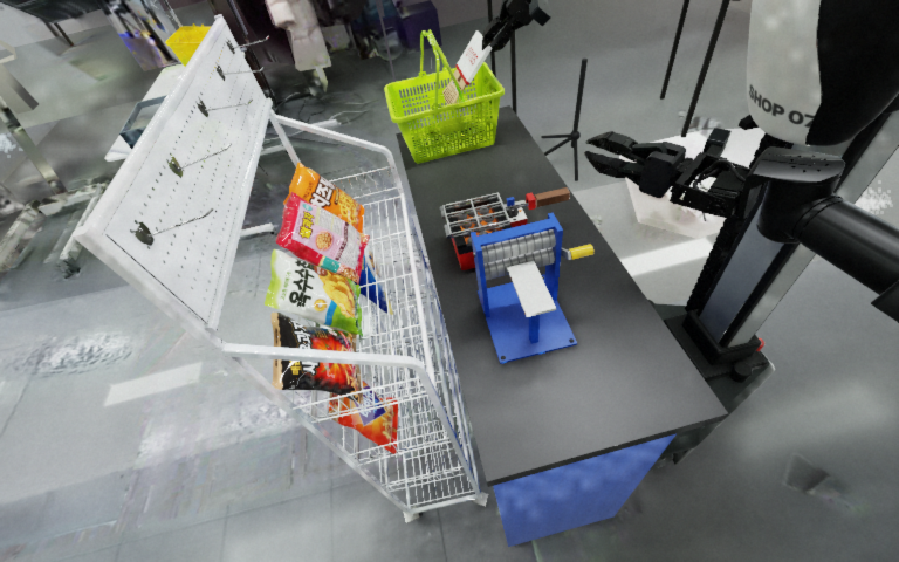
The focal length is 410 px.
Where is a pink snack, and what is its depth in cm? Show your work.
Position in the image: (324, 230)
Edges: (283, 218), (362, 261)
Size in pixels = √((362 − 283)² + (261 − 218)²) = 90 px
Real size ≈ 22.1 cm
Depth = focal length × real size ÷ size in pixels = 410 × 22.1 ÷ 90 = 100.7 cm
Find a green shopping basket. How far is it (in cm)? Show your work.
Position in the image: (454, 124)
Edges: (402, 80), (495, 142)
Size in pixels = √((495 − 402)² + (142 − 80)²) = 112 px
Real size ≈ 37.0 cm
Depth = focal length × real size ÷ size in pixels = 410 × 37.0 ÷ 112 = 135.4 cm
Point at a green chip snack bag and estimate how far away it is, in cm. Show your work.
Position in the image: (337, 312)
Edges: (271, 277), (361, 310)
Size in pixels = √((361 − 271)² + (310 − 277)²) = 96 px
Real size ≈ 21.8 cm
Depth = focal length × real size ÷ size in pixels = 410 × 21.8 ÷ 96 = 93.1 cm
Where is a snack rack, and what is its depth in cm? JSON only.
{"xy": [117, 244], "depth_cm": 42.8}
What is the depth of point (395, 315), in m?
2.094
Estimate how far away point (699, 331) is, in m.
1.371
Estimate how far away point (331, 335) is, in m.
0.822
